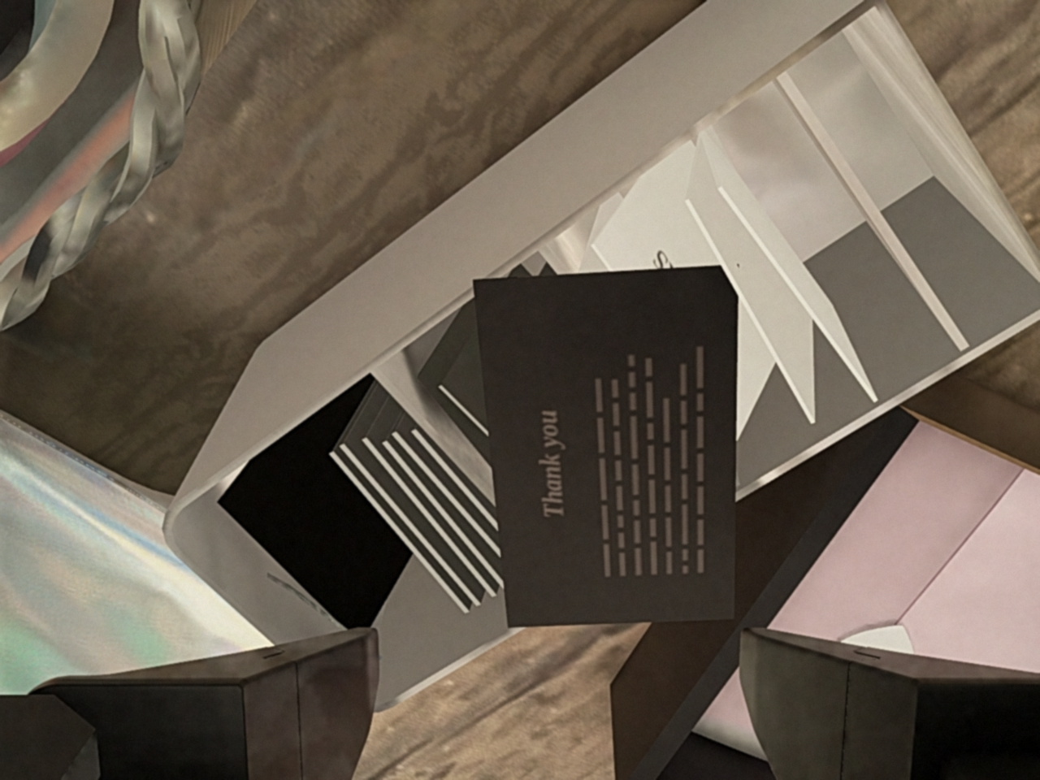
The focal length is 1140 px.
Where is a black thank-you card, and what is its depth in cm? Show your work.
Pixel: (595, 498)
Edge pixels: (490, 455), (736, 441)
Apparent size = sqrt((736 - 490)**2 + (455 - 441)**2) = 246 px
True size ~ 5.4 cm
Depth = focal length * true size / apparent size = 1140 * 5.4 / 246 = 25.0 cm
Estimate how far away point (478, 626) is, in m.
0.287
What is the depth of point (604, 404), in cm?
24.5
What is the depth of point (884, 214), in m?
0.310
